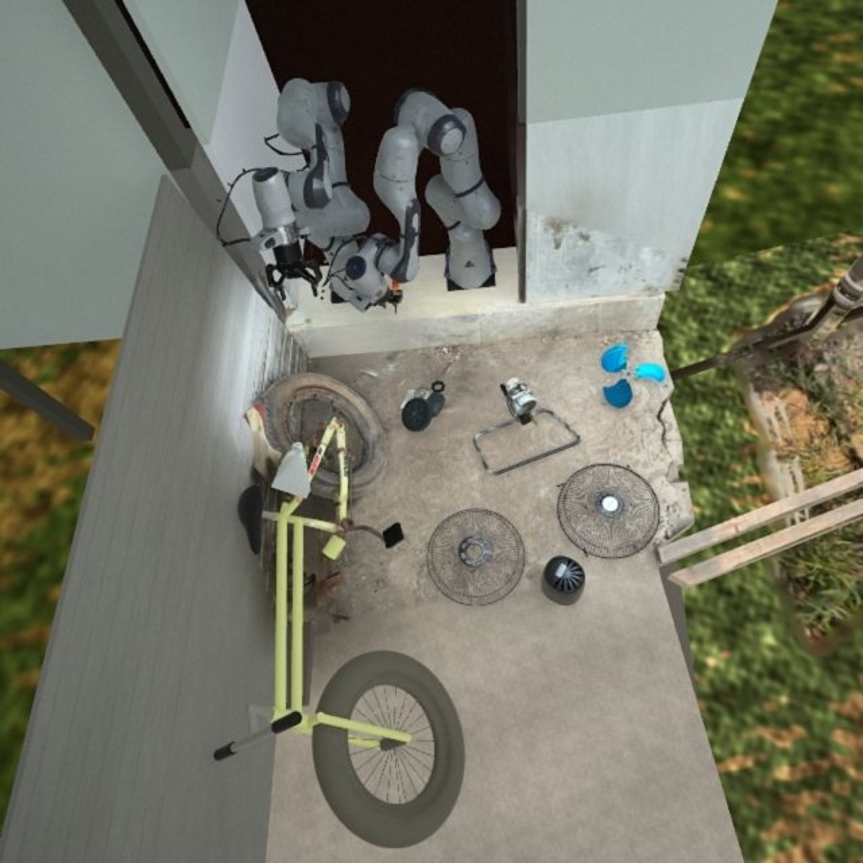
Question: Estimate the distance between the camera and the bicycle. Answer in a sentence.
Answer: The distance between the lens and the bicycle is 1.75 m.

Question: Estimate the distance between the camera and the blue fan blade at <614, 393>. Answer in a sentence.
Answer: The distance between the lens and the blue fan blade at <614, 393> is 2.16 m.

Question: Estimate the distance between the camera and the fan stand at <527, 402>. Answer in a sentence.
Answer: The distance between the lens and the fan stand at <527, 402> is 1.92 m.

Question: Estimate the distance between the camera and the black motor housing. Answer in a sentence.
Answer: The distance between the lens and the black motor housing is 1.79 m.

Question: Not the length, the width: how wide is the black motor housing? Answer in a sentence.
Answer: Edge to edge, the black motor housing spans about 0.13 m.

